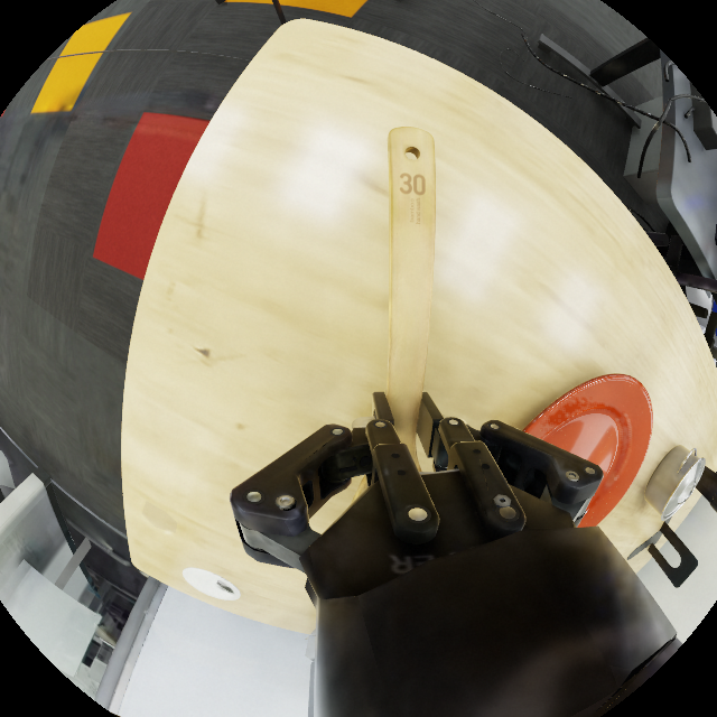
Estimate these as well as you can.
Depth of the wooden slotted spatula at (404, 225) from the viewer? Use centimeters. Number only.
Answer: 13.1
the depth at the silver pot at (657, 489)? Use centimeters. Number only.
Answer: 25.9
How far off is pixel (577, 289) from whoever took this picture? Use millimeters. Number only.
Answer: 200
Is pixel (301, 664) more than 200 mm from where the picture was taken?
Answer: yes
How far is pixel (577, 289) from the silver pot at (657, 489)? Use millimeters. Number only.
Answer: 380
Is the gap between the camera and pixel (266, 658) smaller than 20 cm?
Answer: no
